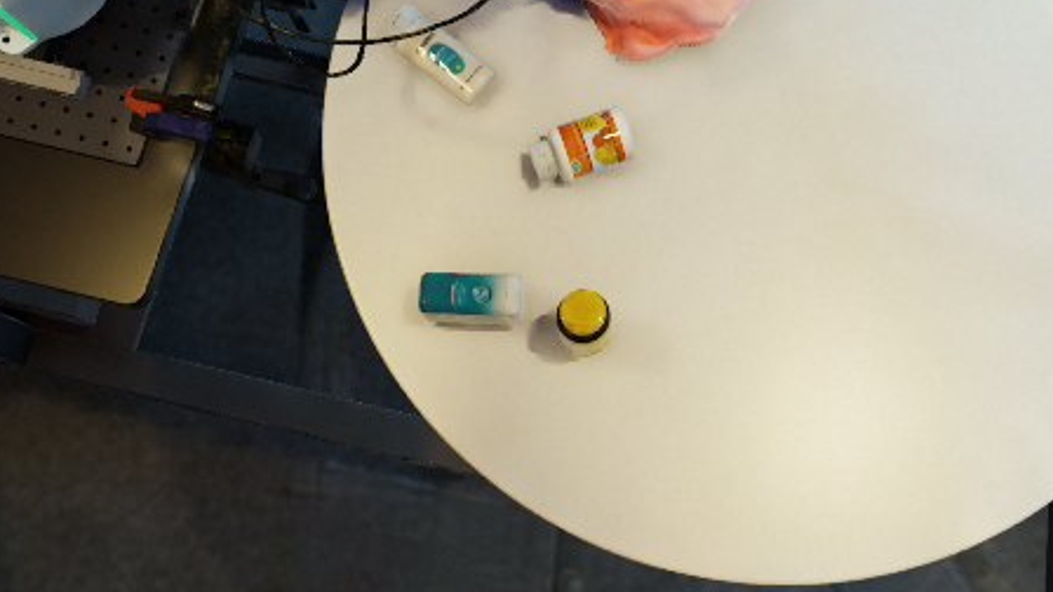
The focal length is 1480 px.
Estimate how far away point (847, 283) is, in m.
1.445
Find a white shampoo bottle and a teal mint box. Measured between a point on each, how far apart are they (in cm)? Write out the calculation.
White shampoo bottle: pixel (428, 50), depth: about 146.9 cm
Teal mint box: pixel (506, 306), depth: about 136.2 cm
Difference in the image plane: about 25.7 cm
Depth difference = 146.9 - 136.2 = 10.7 cm
Distance = sqrt(difference in the image plane^2 + depth difference^2) = sqrt(25.7^2 + 10.7^2) = 27.8 cm
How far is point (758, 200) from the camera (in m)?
1.466
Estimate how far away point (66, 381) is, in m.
2.448
